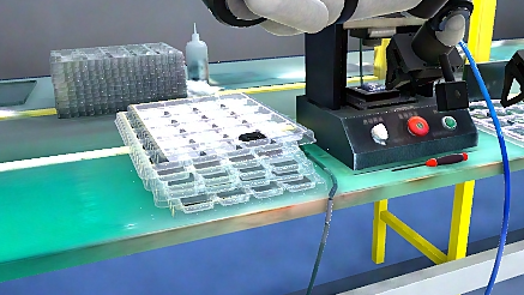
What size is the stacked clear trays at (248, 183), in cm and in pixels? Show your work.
Real size: about 24.7 cm
Edge pixels: (154, 201), (315, 171)
Size in the image = sqrt((315 - 154)^2 + (201 - 171)^2) = 164 px
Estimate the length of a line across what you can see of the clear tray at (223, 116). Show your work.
Real size: about 24.8 cm
Edge pixels: (139, 138), (286, 117)
Size in the image = sqrt((286 - 139)^2 + (138 - 117)^2) = 148 px
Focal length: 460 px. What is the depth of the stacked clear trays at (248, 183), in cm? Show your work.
Depth = focal length * real size / size in the image = 460 * 24.7 / 164 = 69.3 cm
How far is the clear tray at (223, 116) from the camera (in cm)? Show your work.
Depth = focal length * real size / size in the image = 460 * 24.8 / 148 = 77.1 cm
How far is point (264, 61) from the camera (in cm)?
188.3
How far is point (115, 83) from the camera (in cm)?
118.5
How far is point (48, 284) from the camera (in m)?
1.71
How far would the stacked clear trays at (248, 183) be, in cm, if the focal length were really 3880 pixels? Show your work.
Depth = focal length * real size / size in the image = 3880 * 24.7 / 164 = 584.4 cm
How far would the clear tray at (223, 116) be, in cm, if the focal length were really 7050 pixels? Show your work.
Depth = focal length * real size / size in the image = 7050 * 24.8 / 148 = 1181.4 cm
